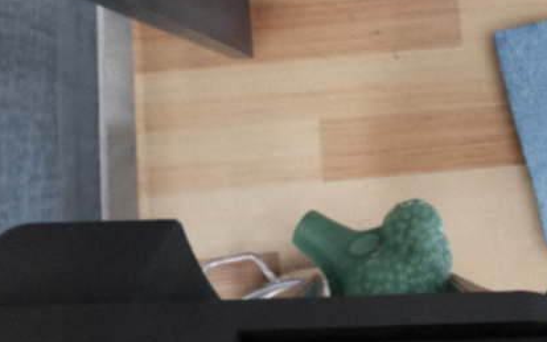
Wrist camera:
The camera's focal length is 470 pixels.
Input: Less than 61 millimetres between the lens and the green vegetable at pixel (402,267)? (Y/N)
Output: N
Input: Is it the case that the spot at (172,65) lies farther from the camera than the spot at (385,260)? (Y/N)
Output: Y
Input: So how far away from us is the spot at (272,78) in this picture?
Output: It's roughly 231 millimetres from the lens.
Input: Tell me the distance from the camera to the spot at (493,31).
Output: It's roughly 202 millimetres from the lens.
